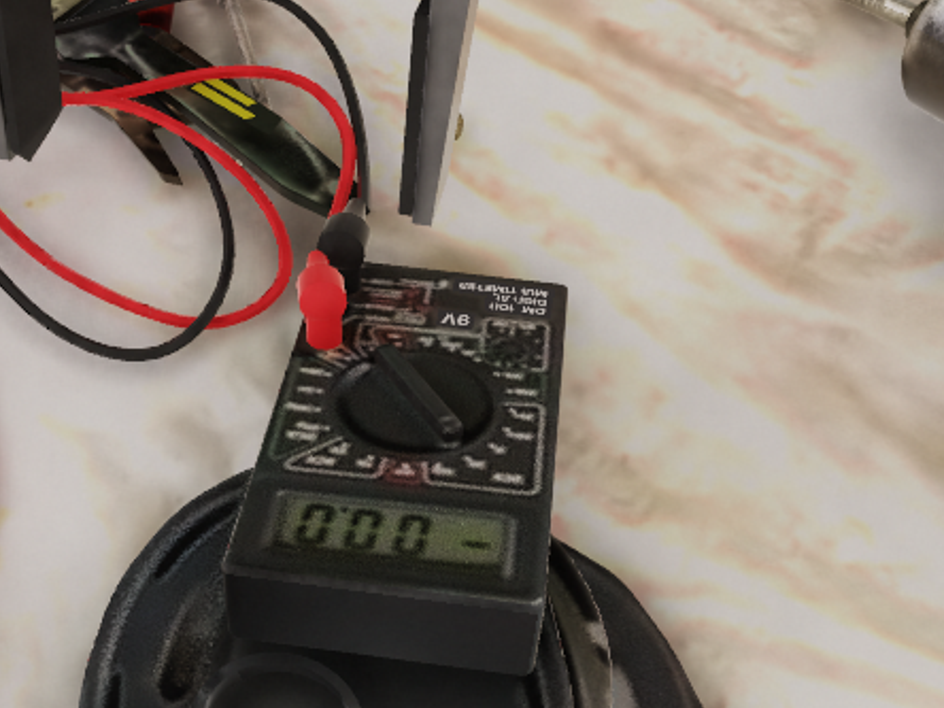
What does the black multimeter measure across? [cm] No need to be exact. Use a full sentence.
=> Side to side, the width of the black multimeter is about 7 centimetres.
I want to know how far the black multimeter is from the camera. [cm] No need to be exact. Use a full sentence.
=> By my estimate, the black multimeter is 30 centimetres from the camera.
